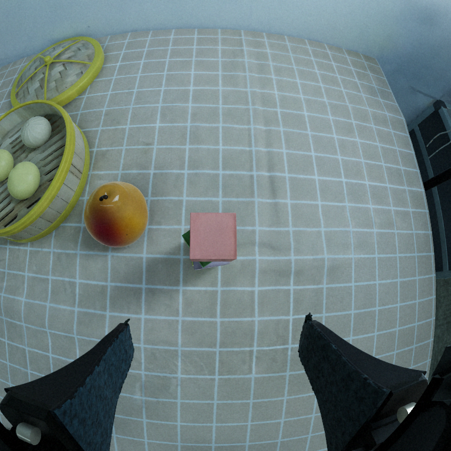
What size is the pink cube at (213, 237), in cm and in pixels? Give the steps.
Actual span ~ 3.8 cm
Endpoints: (213, 212), (213, 261)
Span in the image = 261 - 212 = 49 px
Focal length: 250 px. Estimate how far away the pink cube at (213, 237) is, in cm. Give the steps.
Distance from the camera = focal length * actual span / span in the image = 250 * 3.8 / 49 = 19.4 cm
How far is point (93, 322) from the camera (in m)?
0.290
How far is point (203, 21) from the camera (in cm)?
39.4
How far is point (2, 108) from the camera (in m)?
0.375
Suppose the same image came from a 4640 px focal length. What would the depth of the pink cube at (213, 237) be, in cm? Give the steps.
Distance from the camera = focal length * actual span / span in the image = 4640 * 3.8 / 49 = 359.8 cm
